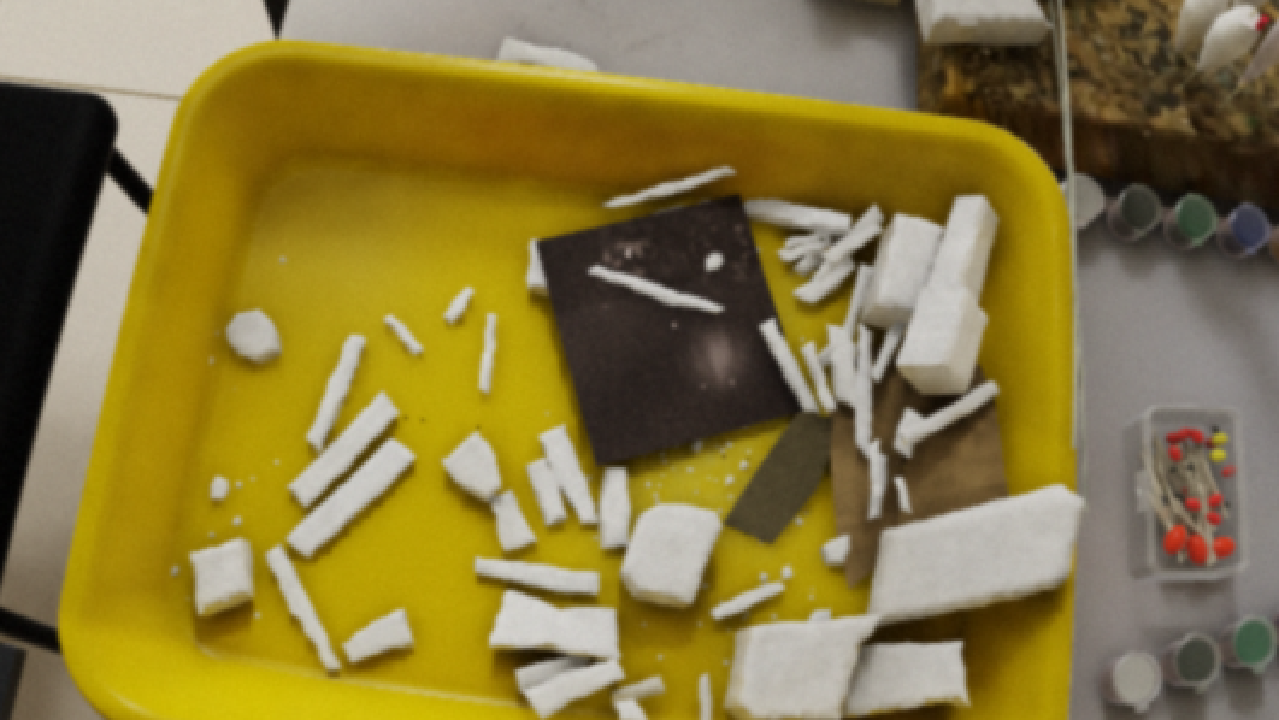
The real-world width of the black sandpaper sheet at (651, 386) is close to 9.5 centimetres.
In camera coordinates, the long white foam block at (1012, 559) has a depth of 44.4 centimetres.
